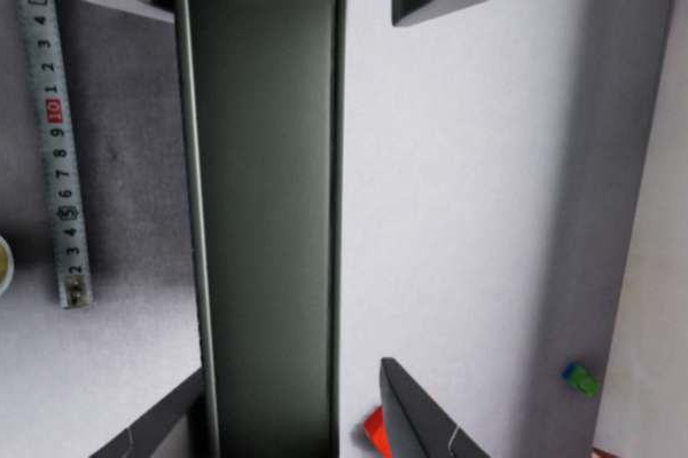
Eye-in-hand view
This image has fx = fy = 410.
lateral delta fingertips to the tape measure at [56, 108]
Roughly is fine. For the tape measure: 12 cm left.
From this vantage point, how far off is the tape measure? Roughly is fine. Roughly 20 cm.
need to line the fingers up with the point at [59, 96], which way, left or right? Easy: left.
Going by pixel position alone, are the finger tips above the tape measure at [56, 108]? No.
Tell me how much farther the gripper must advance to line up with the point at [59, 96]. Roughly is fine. 11 cm or so.
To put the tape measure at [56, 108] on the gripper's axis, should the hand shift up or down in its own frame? It's up in the gripper's frame.
